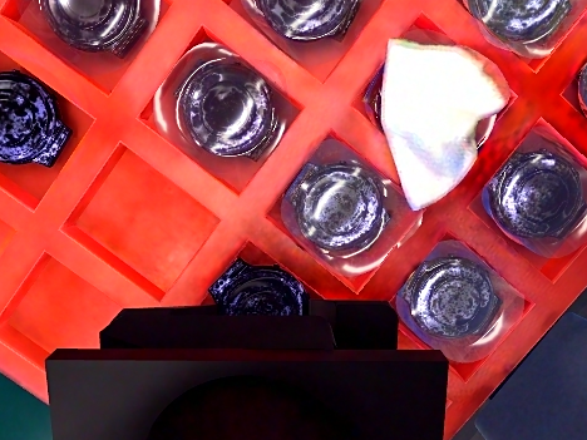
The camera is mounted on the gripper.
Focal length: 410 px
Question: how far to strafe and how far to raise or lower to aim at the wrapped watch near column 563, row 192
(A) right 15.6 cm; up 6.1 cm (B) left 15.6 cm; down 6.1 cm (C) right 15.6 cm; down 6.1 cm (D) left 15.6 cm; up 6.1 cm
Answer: (A)

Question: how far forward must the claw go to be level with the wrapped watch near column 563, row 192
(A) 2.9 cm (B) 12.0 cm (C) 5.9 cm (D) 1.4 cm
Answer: (D)

